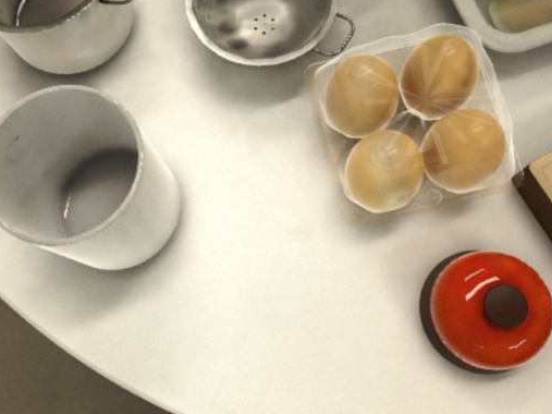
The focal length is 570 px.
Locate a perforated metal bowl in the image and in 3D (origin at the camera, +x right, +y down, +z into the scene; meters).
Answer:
[292,2], at (0.011, -0.140, 0.384)

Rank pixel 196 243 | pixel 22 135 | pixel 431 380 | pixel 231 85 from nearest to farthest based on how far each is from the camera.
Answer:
pixel 22 135
pixel 431 380
pixel 196 243
pixel 231 85

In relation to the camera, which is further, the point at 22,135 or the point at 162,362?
the point at 162,362

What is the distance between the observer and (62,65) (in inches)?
14.60

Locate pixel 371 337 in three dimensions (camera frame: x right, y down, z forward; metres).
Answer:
(0.057, 0.077, 0.342)

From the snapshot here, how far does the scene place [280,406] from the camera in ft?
1.096

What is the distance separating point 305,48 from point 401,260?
0.468ft

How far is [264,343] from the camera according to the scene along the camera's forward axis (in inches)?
13.48

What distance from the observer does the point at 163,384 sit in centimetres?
33.9

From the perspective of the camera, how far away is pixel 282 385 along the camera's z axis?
337mm

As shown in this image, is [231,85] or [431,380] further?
[231,85]

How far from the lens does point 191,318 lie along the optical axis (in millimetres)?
347

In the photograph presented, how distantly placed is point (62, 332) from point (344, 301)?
173 mm

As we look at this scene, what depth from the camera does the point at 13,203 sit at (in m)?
0.296

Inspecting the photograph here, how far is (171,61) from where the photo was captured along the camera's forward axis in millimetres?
388

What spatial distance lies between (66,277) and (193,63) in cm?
16.4

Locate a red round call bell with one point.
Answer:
[487, 311]

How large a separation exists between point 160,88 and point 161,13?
0.191 feet

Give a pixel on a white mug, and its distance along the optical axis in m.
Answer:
[51,175], 0.342 m

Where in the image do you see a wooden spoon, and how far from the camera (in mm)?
[543, 7], 381 mm

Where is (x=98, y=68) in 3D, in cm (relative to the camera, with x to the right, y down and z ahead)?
(-12.3, -9.7, 38.8)
